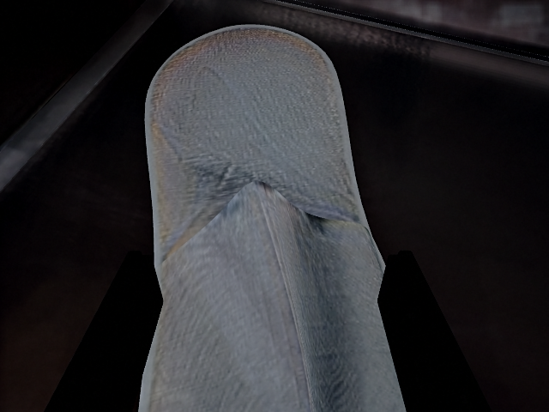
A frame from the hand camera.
**Question:** Which is in closer range of the fingertips, point (120, 183) or point (345, 235)? Use a full sentence.
**Answer:** Of point (120, 183) and point (345, 235), the manipulator's fingertips sit nearer to point (345, 235).

**Question:** Test item: indicate whether point (340, 174) is located left or right of the gripper. Use a full sentence.
**Answer:** Aligning the TCP with point (340, 174) requires a shift to the right.

**Question:** Measured only along the gripper's pointing direction, how far away from the fingertips is point (340, 174)? Use a full sentence.
**Answer:** The approach depth from the fingertips to point (340, 174) is about 8 cm.

